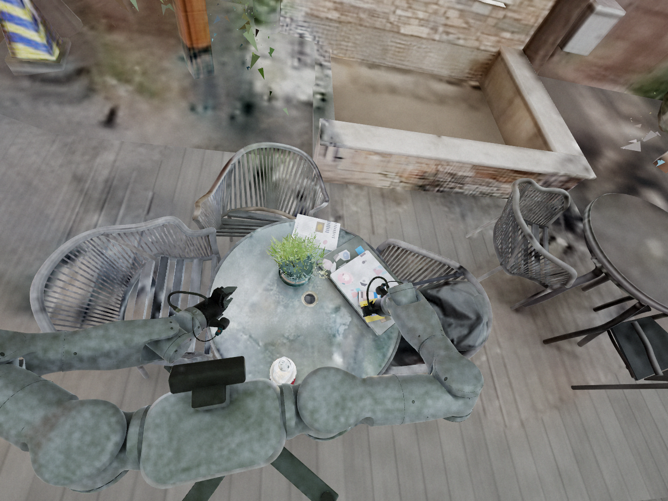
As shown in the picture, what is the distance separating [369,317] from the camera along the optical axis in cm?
117.0

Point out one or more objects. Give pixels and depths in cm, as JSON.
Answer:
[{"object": "potted plant", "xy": [301, 263], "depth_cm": 122.4}, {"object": "chair", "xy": [142, 272], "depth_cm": 144.6}]

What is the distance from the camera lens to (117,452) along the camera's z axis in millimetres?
481

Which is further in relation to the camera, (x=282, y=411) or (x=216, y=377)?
(x=282, y=411)

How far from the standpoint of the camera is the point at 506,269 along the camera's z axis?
6.254ft

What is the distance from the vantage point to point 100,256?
1256 millimetres

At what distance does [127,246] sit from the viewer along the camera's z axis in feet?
4.393

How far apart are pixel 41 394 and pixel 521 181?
84.64 inches

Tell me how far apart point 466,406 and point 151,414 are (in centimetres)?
57.8

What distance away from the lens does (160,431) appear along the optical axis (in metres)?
0.485

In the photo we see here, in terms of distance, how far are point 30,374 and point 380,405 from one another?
2.067ft

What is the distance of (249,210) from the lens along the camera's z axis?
1736mm

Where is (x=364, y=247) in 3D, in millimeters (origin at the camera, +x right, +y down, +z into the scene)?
(134, -15, 1384)

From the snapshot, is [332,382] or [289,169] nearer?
[332,382]

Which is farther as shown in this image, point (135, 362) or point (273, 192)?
point (273, 192)

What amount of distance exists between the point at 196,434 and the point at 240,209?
4.477 feet

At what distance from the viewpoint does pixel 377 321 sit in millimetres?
1196

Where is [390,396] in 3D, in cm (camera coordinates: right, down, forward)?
(10.7, 27.9, 59.1)
